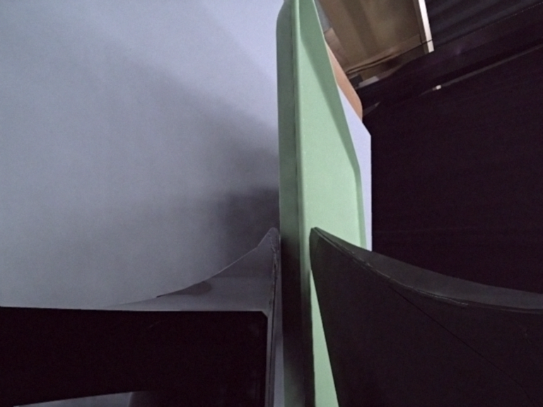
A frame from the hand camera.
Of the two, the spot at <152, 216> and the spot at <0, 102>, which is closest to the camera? The spot at <0, 102>
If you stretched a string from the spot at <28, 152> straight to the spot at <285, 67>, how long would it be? 0.124 m
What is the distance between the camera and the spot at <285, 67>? 0.095 m
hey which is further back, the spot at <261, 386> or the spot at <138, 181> The spot at <138, 181>
